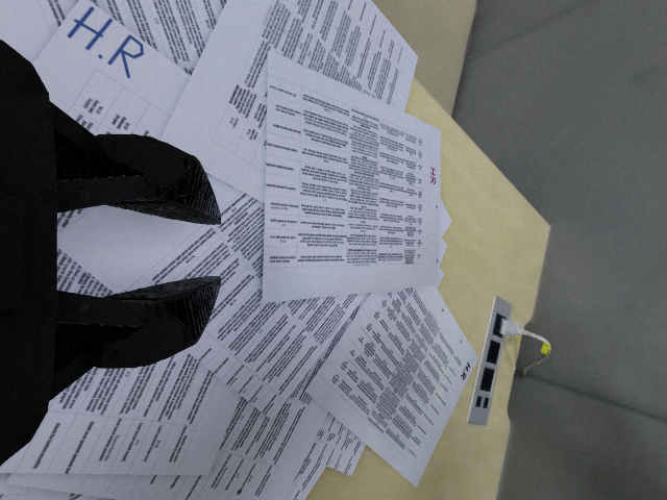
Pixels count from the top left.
> What's the camera's distance to the silver power outlet strip at [487, 384]?
~0.530m
> Q: distance between the silver power outlet strip at [487, 384] and the printed sheet at [231, 68]?
~0.572m
> Please compute the straight-line distance between the point at [326, 347] and the point at [265, 373].
~0.068m
> is the printed sheet at [231, 68] further away than 0.12m from cam
yes
> Seen from the camera, which is farther off, the point at [265, 373] or the point at [436, 422]?
the point at [436, 422]
> What's the additional depth of the point at [230, 336] compared with the point at [88, 338]?
~0.151m
> Pick the farther one: the point at [204, 2] or the point at [326, 347].
the point at [326, 347]
